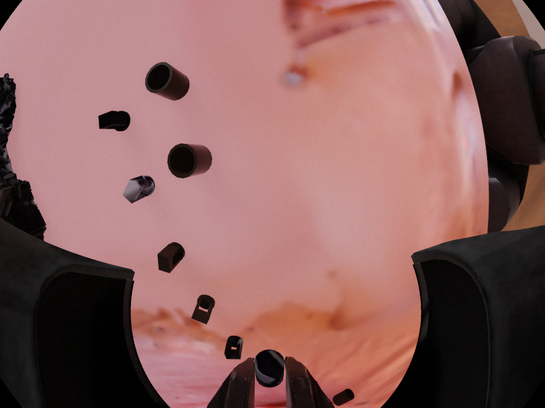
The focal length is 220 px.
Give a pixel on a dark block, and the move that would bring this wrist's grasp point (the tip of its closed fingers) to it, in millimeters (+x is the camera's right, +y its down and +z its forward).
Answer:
[172,249], offset (-53, -55, 16)

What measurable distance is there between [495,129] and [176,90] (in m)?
0.28

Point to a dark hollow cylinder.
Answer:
(182,157)

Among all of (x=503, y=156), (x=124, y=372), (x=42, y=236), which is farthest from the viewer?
(x=503, y=156)

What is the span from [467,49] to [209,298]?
0.34m

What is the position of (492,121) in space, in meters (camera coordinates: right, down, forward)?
(0.222, -0.083, 0.135)

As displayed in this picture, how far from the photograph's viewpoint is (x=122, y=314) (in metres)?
0.01

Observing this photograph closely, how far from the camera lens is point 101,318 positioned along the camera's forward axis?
12 millimetres

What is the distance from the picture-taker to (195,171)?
8.8cm

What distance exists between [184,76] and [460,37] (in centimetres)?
26.3

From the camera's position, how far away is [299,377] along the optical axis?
0.07 meters

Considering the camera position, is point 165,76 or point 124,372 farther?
point 165,76

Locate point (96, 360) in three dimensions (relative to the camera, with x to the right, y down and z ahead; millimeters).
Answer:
(-13, 12, 10)

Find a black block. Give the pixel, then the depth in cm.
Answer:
(105,120), 8.3 cm

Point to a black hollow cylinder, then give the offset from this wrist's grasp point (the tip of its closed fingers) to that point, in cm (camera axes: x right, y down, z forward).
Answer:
(178, 86), offset (-4.0, -13.2, -1.1)

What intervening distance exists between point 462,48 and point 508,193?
17.0 centimetres

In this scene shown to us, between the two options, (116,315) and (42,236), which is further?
(42,236)

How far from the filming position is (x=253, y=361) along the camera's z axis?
0.286 feet

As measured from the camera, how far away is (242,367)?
7.7cm

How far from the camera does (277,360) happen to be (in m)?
0.09

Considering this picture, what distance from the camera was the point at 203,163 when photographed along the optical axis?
0.09 metres

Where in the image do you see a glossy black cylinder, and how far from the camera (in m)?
[264,373], 0.081 m
